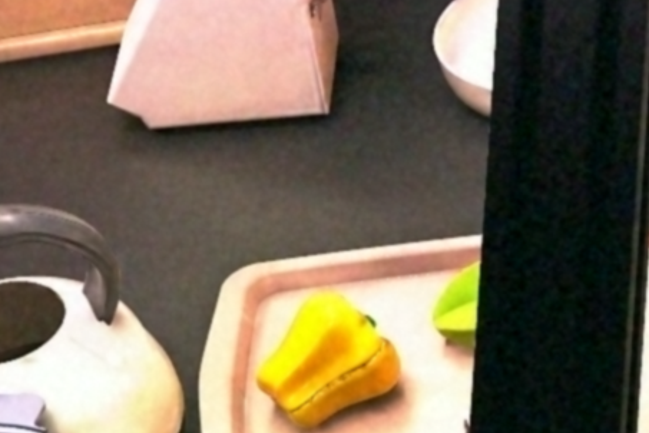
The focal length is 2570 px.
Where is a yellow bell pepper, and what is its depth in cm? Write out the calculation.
Pixel: (321, 347)
Endpoints: (284, 411), (373, 318)
Span in the image = √((373 - 284)² + (411 - 318)²) = 129 px
True span ≈ 5.5 cm
Distance from the camera = focal length × true span / span in the image = 2570 × 5.5 / 129 = 109.6 cm
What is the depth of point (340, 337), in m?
1.045
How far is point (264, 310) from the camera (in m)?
1.133
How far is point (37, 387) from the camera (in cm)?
101.3
